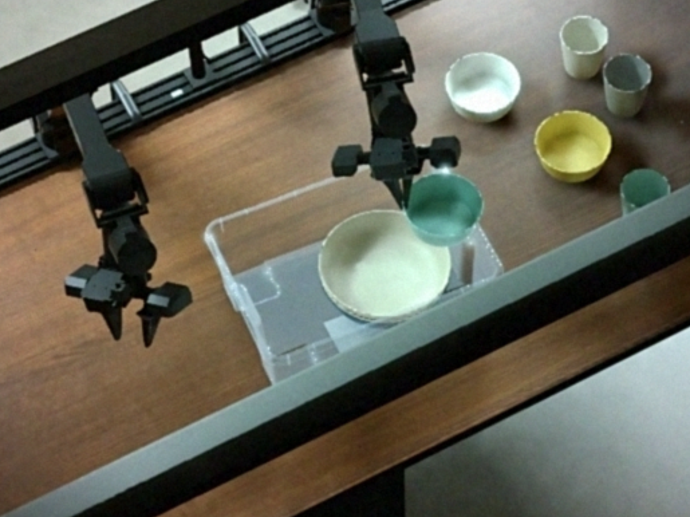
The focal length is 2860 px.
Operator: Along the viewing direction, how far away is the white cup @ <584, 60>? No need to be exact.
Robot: The white cup @ <584, 60> sits about 4.6 m away.
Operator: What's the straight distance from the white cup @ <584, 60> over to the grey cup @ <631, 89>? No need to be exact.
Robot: They're about 0.1 m apart.
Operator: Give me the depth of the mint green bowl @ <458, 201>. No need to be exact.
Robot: Looks like 4.3 m.
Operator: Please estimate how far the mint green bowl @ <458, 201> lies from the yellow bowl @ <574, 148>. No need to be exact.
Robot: Close to 0.3 m.
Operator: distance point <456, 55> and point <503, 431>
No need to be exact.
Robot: Around 0.8 m.
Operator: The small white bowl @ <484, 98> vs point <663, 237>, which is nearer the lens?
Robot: It's point <663, 237>.
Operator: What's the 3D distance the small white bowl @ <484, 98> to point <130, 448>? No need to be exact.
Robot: roughly 0.8 m
